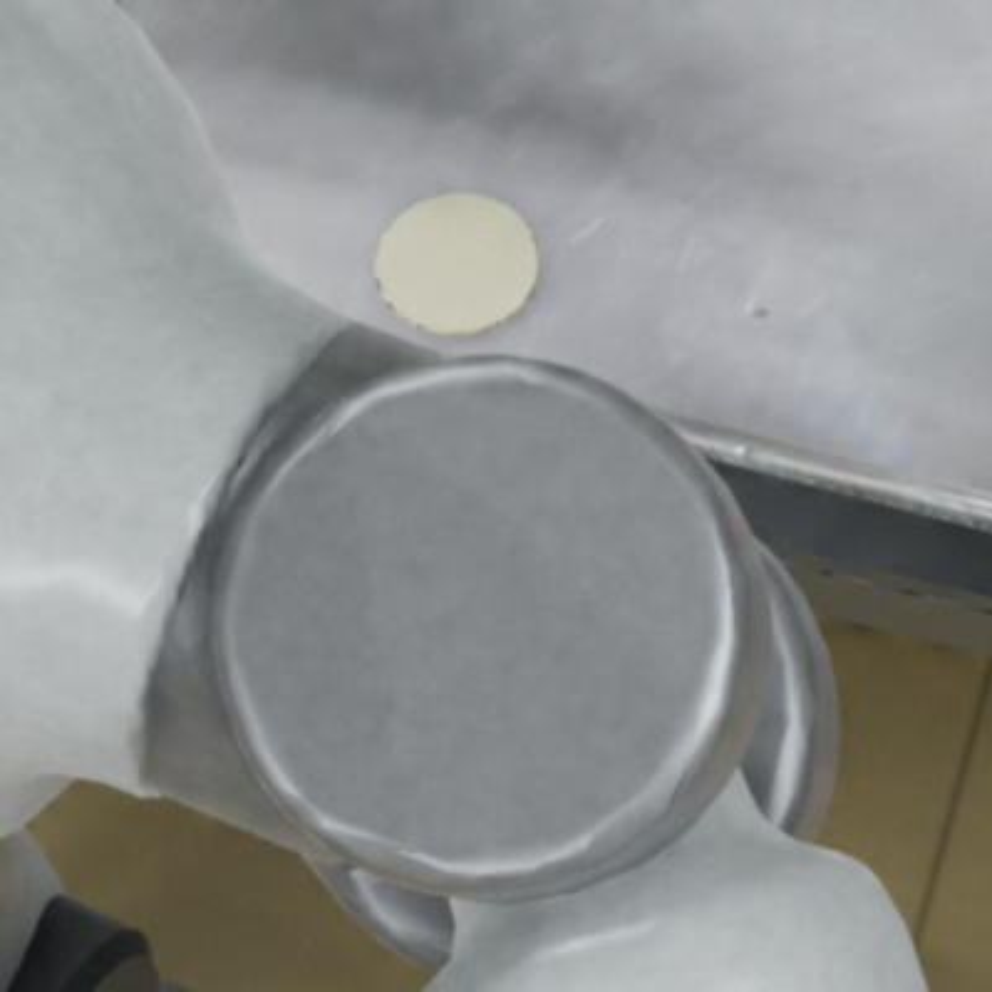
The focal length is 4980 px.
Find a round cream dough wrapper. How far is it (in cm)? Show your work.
Pixel: (457, 251)
Opposite edges: (375, 264), (540, 264)
Apparent size = 540 − 375 = 165 px
True size ≈ 4.5 cm
Distance from the camera = focal length × true size / apparent size = 4980 × 4.5 / 165 = 135.8 cm
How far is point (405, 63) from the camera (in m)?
1.38
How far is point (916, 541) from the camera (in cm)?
203.3
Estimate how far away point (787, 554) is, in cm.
203.7
